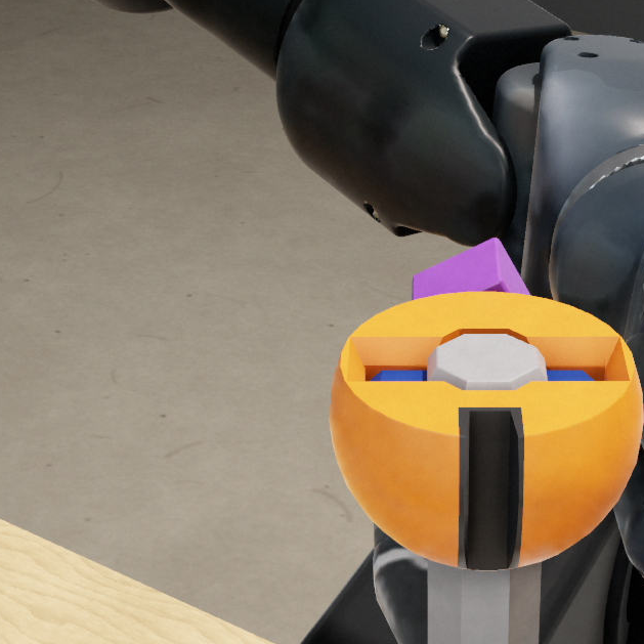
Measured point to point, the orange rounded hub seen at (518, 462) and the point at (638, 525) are 2.7 inches apart.
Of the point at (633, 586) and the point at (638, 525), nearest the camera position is the point at (638, 525).
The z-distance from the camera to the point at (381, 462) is 8.9 inches.
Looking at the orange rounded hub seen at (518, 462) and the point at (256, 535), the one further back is the point at (256, 535).
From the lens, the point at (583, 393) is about 9.0 inches away.
